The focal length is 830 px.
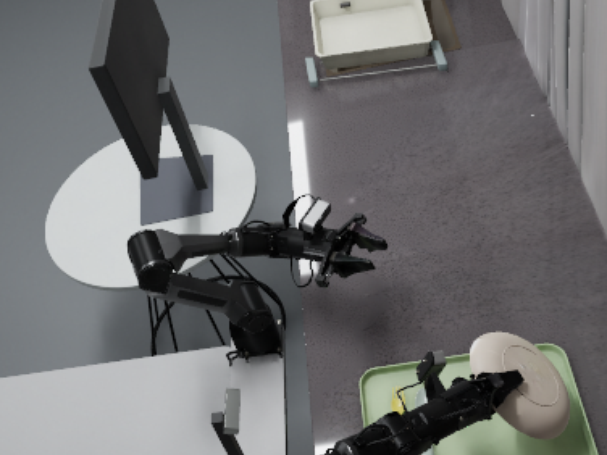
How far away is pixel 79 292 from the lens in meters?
2.96

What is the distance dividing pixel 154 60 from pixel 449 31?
0.82 meters

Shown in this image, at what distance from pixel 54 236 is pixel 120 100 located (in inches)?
26.92

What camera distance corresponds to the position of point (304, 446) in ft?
7.83

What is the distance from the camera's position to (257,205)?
3063 mm

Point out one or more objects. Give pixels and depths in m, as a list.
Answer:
- cream plate (535,404): 1.310 m
- white rectangular container (349,34): 2.283 m

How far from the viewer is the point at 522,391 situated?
1314 millimetres

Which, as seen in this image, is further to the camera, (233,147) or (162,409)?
(233,147)

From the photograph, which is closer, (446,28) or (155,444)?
(155,444)

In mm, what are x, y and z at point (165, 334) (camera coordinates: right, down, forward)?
(-459, 357, 2755)

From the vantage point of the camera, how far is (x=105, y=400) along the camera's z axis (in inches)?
69.78

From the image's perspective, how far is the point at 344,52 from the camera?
2.14 metres

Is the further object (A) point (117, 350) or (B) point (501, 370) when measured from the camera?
(A) point (117, 350)

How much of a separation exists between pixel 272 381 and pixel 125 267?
568 millimetres

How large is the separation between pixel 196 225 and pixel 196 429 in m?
0.61

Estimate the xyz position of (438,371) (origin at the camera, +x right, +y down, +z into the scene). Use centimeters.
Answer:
(21.2, 22.8, 132.0)

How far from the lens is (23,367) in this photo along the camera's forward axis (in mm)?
2791

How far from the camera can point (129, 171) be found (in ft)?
7.60
